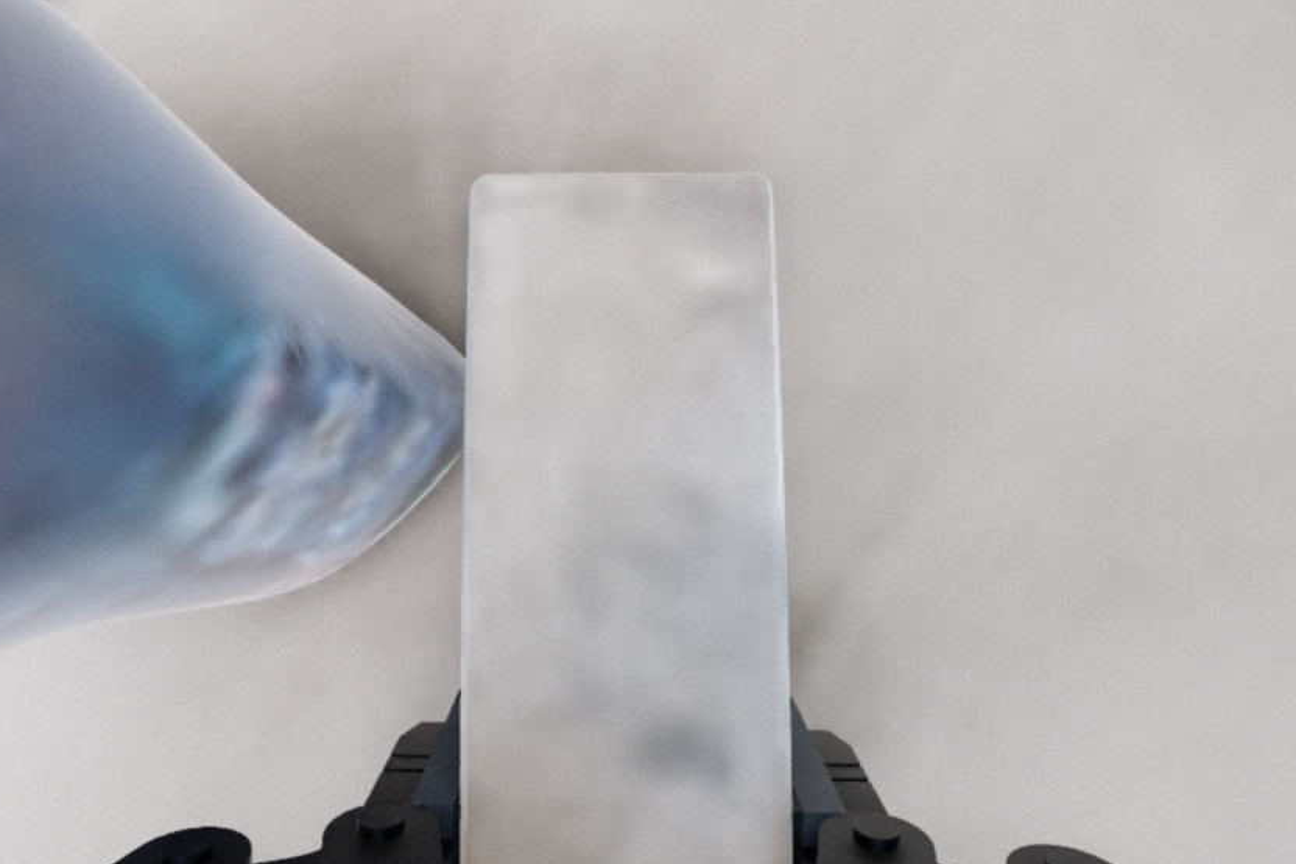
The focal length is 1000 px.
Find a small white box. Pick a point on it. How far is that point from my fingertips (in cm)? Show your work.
Where the fingertips would meet: at (624, 773), depth ≈ 14.5 cm
Small white box: at (647, 853), depth ≈ 11.0 cm
Forward = object depth - fingertip depth = 11.0 - 14.5 = -3.5 cm
Right of the fingertips ≈ 0.3 cm
Down from the fingertips ≈ -0.5 cm
Total distance = √(forward² + right² + down²) = √((-3.5)² + 0.3² + (-0.5)²) = 3.5 cm
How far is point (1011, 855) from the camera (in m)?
0.10
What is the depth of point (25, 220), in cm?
7.2
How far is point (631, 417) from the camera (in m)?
0.12
